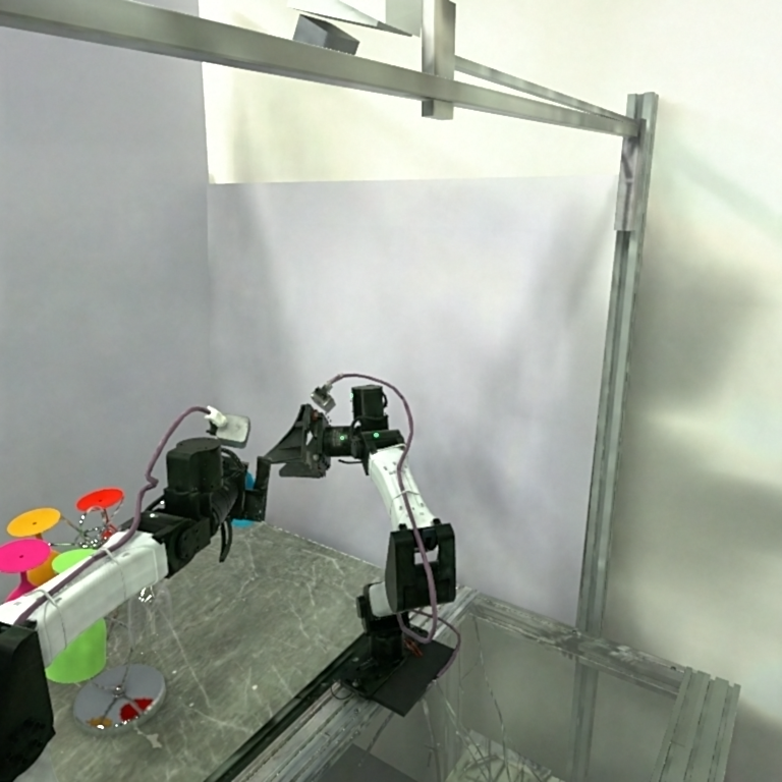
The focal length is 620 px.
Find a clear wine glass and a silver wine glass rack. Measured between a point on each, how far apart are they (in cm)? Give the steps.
Clear wine glass: pixel (151, 624), depth ≈ 94.2 cm
Silver wine glass rack: pixel (119, 699), depth ≈ 105.6 cm
Gap in the image plane ≈ 19.5 cm
Depth gap = 105.6 − 94.2 = 11.4 cm
Distance = √(gap in the image plane² + depth gap²) = √(19.5² + 11.4²) = 22.6 cm
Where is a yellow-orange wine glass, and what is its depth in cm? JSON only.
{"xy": [28, 525], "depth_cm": 98.9}
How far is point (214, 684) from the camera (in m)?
1.114
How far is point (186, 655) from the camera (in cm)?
118.6
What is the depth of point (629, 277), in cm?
105.9
